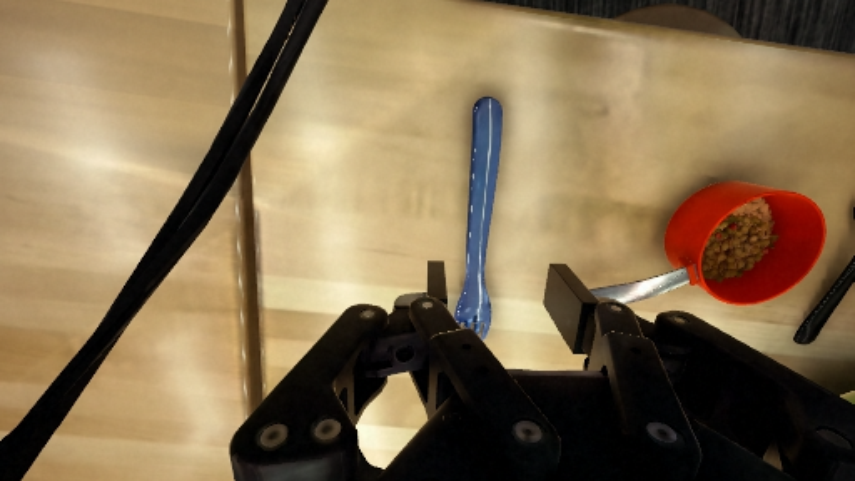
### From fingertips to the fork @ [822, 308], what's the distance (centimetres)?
27.8 cm

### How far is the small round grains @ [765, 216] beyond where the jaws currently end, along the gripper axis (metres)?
0.076 m

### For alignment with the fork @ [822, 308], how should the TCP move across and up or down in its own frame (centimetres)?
Right: 25.9 cm, down: 6.3 cm

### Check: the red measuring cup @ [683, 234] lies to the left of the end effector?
No

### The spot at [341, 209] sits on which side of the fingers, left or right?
Left

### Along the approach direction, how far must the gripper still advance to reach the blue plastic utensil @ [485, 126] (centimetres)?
7.6 cm

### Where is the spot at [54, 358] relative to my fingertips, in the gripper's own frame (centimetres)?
Left: 31.1 cm, down: 10.4 cm, forward: 8.3 cm

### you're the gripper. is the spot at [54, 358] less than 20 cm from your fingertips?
No

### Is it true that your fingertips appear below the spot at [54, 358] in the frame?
No

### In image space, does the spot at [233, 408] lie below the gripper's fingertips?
Yes

